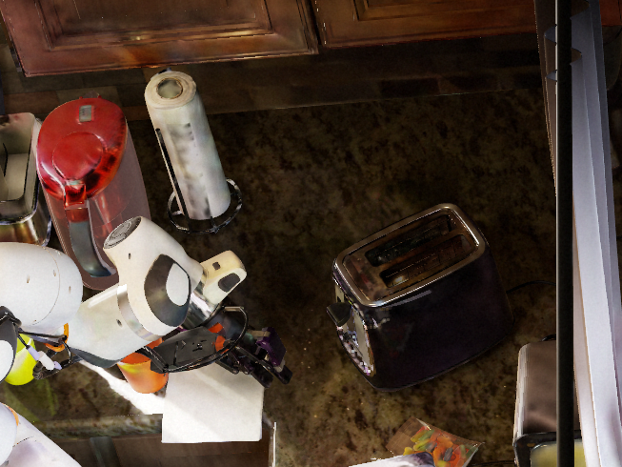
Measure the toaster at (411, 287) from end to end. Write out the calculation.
Real span ≈ 23.7 cm
Edges: (385, 226), (449, 371)
Span in pixels = √((449 - 385)² + (371 - 226)²) = 158 px
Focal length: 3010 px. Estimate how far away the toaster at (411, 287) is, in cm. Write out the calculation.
Distance from the camera = focal length · real span / span in pixels = 3010 · 23.7 / 158 = 451.5 cm
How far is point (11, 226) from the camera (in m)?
4.70
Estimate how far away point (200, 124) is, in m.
4.61
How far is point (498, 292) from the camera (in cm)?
445.1
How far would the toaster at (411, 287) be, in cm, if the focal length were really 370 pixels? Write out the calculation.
Distance from the camera = focal length · real span / span in pixels = 370 · 23.7 / 158 = 55.5 cm
